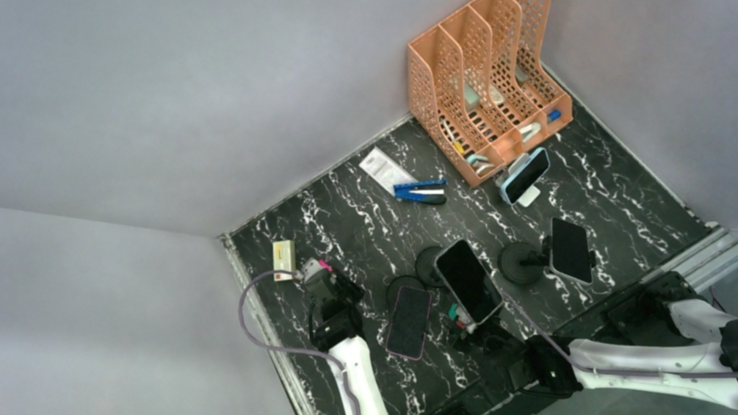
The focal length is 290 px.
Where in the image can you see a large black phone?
(472, 286)

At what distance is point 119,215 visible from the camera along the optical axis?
23.74 inches

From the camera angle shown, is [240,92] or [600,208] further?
[600,208]

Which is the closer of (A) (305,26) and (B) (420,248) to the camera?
(A) (305,26)

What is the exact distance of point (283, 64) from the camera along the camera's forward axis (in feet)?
1.664

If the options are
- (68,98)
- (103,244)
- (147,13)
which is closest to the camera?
(147,13)

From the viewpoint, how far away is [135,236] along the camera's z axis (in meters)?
0.649

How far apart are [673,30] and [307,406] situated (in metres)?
1.204

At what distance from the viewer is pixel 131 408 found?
45.9cm

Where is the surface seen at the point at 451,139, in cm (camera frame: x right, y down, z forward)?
(24.9, -20.3, 86.8)

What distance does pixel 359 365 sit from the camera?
1.490 ft

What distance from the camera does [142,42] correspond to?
1.184 ft

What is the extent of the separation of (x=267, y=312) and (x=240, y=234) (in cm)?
25.5

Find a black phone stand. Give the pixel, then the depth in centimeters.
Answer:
(524, 263), 72.5 centimeters

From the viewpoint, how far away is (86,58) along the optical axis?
343 mm

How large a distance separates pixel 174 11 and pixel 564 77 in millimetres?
1002

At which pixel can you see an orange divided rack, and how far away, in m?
[427,59], 0.742 m

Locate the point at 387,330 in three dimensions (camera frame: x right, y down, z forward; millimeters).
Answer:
(50, 334, 792)

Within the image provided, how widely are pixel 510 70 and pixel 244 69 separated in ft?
2.208

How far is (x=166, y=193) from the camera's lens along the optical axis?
62.4 cm
